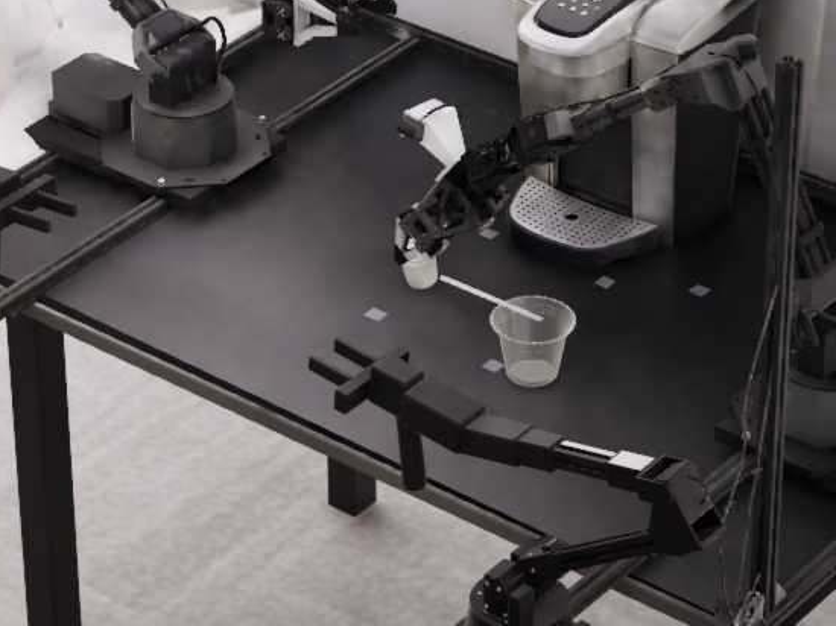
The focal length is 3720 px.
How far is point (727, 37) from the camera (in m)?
4.293
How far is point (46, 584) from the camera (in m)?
4.658
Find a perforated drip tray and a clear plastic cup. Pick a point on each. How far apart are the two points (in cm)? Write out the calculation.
Perforated drip tray: pixel (547, 208), depth: about 440.6 cm
Clear plastic cup: pixel (520, 335), depth: about 418.0 cm
Offset in the image plane: about 14.4 cm
Depth offset = 440.6 - 418.0 = 22.6 cm
Total distance = sqrt(offset in the image plane^2 + depth offset^2) = sqrt(14.4^2 + 22.6^2) = 26.8 cm
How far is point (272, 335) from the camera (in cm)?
424.2
